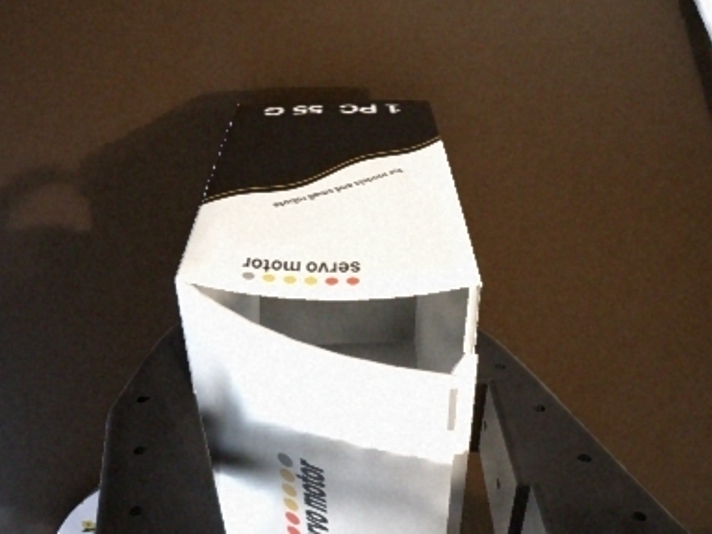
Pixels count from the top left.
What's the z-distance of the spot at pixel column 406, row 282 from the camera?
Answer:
9 cm or so.
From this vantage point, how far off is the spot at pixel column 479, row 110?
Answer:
17 cm, roughly.
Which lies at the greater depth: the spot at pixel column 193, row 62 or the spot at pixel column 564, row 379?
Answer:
The spot at pixel column 564, row 379 is further.
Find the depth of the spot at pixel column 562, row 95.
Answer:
The depth is 17 cm.
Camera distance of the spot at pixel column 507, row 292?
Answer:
I'd estimate 20 cm.
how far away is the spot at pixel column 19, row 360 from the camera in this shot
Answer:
Around 20 cm.
